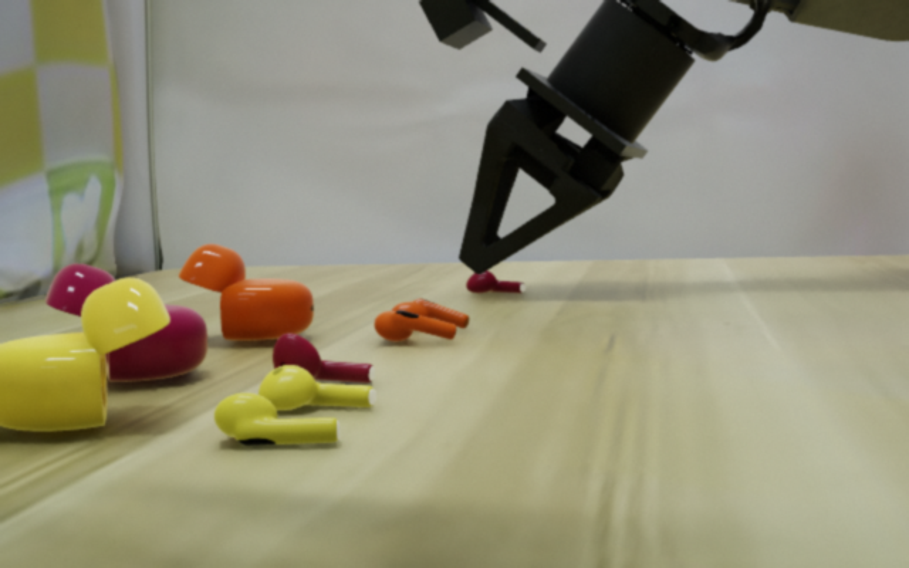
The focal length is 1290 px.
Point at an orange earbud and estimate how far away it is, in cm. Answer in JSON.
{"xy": [391, 331], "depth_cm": 51.2}
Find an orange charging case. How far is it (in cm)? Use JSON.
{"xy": [263, 307], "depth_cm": 51.9}
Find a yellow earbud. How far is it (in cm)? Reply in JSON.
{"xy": [237, 421], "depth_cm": 32.4}
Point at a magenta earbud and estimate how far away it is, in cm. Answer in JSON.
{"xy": [479, 281], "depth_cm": 70.8}
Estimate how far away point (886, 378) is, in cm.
40.0
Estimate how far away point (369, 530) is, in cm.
24.7
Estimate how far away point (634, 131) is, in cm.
66.7
